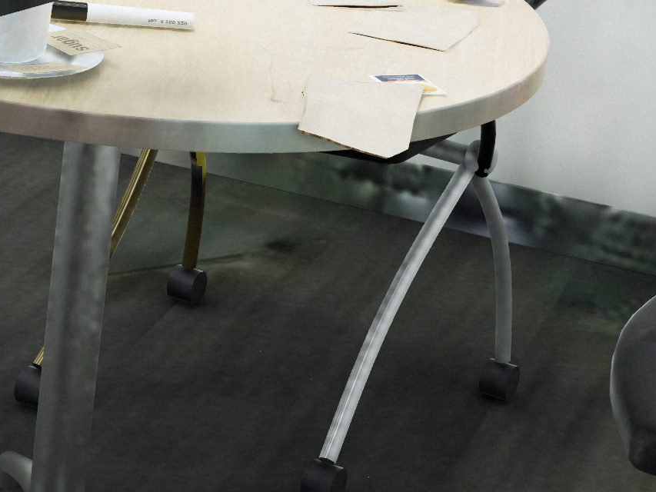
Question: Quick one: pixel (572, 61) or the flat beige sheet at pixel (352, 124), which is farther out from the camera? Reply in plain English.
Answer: It's pixel (572, 61).

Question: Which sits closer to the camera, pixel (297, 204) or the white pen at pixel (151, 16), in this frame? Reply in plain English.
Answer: It's the white pen at pixel (151, 16).

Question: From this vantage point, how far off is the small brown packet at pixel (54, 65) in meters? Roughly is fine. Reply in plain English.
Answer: Depth: 2.4 m.

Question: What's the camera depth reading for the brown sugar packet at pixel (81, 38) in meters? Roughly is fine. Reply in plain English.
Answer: Depth: 2.5 m.

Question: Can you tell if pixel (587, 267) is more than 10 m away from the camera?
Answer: No.

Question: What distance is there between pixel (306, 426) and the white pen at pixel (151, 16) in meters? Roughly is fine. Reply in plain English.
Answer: Around 1.1 m, point to point.

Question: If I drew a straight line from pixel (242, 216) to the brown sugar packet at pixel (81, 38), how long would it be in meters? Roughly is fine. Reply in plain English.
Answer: Somewhere around 1.8 m.

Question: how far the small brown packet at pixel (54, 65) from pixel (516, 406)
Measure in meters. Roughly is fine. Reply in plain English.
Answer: About 1.5 m apart.

